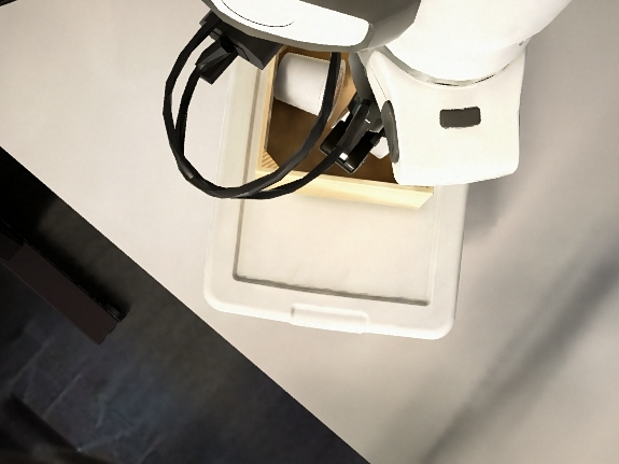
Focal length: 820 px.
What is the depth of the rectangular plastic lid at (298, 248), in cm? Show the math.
Real span ≈ 19.9 cm
Opposite edges: (207, 241), (460, 262)
Span in pixels = √((460 - 207)² + (262 - 241)²) = 254 px
Distance = focal length × real span / span in pixels = 820 × 19.9 / 254 = 64.2 cm
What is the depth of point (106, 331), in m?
1.71
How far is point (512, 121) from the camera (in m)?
0.41
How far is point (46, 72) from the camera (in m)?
0.77
